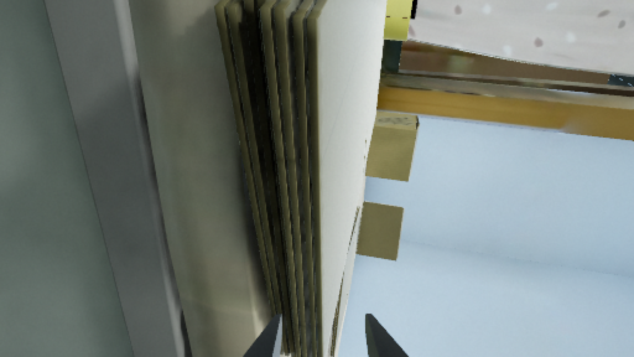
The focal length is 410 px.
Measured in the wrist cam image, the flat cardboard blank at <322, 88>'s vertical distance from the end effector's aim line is 2.7 inches up.
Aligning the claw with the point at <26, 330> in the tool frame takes 8.2 inches left and 4.0 inches down.
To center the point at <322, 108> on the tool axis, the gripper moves 0.0 inches left and 2.5 inches up.
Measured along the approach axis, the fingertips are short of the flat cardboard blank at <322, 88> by 0.4 inches.
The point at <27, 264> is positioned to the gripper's left.
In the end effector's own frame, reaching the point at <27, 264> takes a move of 7.2 inches left, 1.6 inches down and 4.8 inches forward.
